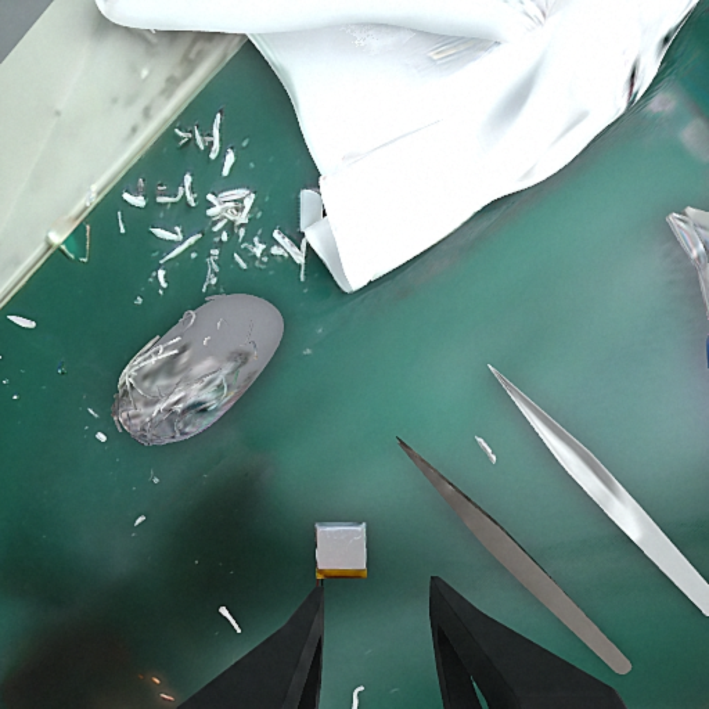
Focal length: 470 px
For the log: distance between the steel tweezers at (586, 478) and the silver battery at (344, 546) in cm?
around 9.0 centimetres
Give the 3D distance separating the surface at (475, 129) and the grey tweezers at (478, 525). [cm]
around 13.2 centimetres
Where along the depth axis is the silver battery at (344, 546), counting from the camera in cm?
around 17.3 centimetres
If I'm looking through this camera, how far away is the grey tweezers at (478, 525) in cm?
around 16.9 centimetres
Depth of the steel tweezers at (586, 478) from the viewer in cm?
around 16.6 centimetres
